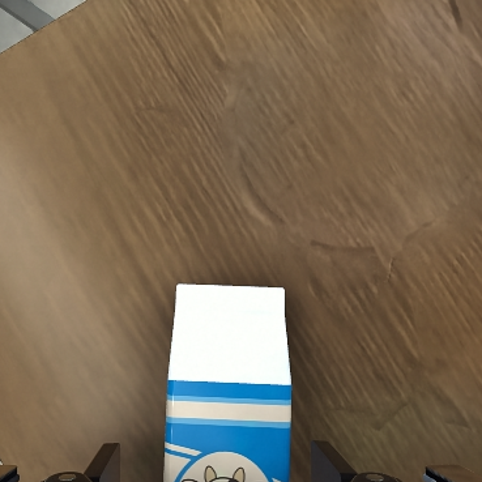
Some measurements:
pixel (x=255, y=256) lateral side relative to the gripper = right
pixel (x=255, y=256) z distance from camera (cm) = 19.7
pixel (x=269, y=89) in-plane end effector correction (cm; count left and down as positive) = [-2.3, -14.5]
remaining stroke from fingertips to pixel (x=269, y=89) (cm) = 0.7
